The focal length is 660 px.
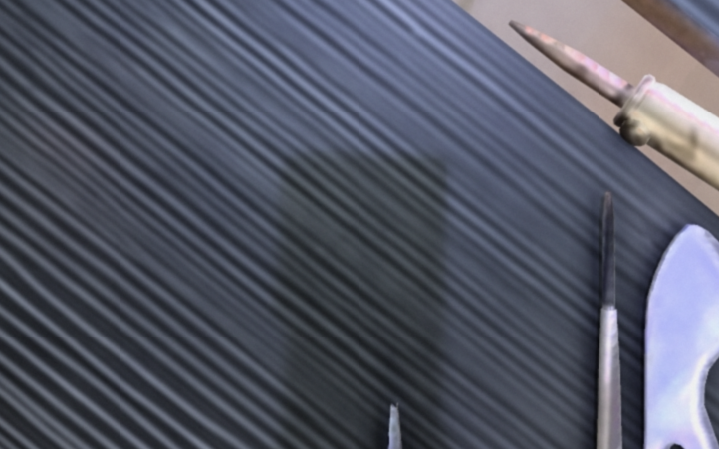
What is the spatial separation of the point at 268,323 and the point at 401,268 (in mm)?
24

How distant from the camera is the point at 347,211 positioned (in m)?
0.109

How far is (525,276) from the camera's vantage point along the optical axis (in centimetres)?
10.7

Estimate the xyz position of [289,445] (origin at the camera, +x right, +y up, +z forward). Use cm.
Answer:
(-1.1, -3.6, 11.3)

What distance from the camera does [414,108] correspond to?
0.352 ft

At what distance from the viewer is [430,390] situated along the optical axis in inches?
4.33

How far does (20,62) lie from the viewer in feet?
0.370

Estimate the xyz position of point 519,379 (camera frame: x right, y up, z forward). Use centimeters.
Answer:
(2.6, -2.5, 10.9)

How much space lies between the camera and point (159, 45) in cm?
11.0

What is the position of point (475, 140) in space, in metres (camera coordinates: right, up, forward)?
(0.019, 0.014, 0.107)

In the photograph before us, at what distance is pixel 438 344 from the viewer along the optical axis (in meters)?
0.109

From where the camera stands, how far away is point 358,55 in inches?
4.23

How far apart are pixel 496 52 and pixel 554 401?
0.058 m

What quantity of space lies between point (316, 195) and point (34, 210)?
4.6 cm

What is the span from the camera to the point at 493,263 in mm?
108

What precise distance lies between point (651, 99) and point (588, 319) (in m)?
0.037

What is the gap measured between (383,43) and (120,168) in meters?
0.048
